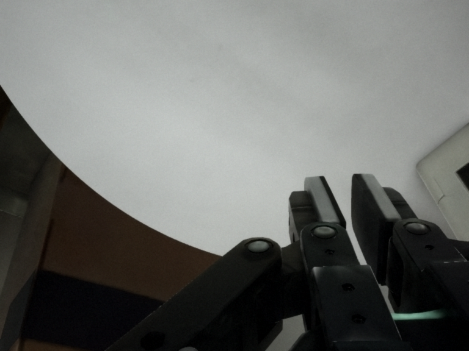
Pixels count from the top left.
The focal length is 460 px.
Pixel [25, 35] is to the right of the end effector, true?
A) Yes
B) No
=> B)
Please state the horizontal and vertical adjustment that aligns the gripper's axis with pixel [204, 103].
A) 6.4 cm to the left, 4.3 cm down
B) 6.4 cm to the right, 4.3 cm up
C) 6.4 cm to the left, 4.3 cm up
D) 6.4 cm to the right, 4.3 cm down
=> A)
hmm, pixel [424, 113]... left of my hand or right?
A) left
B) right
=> B)
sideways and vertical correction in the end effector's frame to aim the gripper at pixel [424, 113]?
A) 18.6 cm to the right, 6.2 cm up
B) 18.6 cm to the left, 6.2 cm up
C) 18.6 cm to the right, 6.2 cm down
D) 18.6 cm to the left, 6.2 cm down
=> C)
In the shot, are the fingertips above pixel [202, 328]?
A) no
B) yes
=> B)
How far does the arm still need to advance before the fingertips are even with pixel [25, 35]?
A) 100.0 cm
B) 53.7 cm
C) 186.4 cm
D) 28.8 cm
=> D)
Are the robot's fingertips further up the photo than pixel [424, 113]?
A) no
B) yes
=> A)
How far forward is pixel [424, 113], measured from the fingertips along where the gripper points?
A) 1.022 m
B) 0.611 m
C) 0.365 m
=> C)
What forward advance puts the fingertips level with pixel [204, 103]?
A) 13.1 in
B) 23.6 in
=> A)
